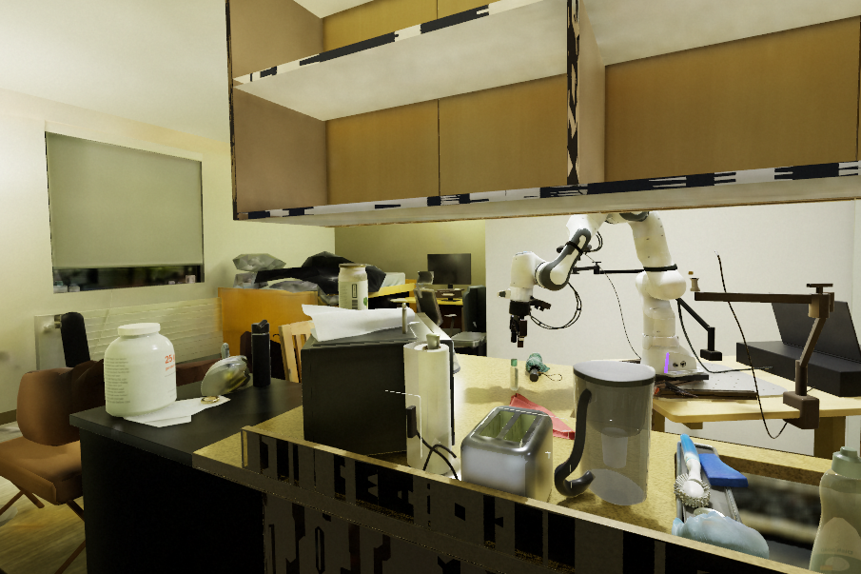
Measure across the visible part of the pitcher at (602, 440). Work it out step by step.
Actual span ≈ 16.2 cm
Edge pixels: (574, 437), (650, 445)
Apparent span = √((650 − 574)² + (445 − 437)²) = 76 px
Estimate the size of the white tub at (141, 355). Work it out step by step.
Actual span ≈ 30.4 cm
Edge pixels: (137, 323), (142, 414)
Apparent span = √((142 − 137)² + (414 − 323)²) = 91 px
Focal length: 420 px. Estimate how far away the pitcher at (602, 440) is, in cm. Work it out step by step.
Distance from the camera = focal length × actual span / apparent span = 420 × 16.2 / 76 = 89.5 cm
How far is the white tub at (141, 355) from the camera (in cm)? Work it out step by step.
Distance from the camera = focal length × actual span / apparent span = 420 × 30.4 / 91 = 140.3 cm
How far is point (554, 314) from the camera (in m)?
3.284
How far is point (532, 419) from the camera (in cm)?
91.1
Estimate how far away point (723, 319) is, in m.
2.786
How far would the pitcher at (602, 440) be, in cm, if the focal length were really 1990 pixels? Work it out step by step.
Distance from the camera = focal length × actual span / apparent span = 1990 × 16.2 / 76 = 424.2 cm
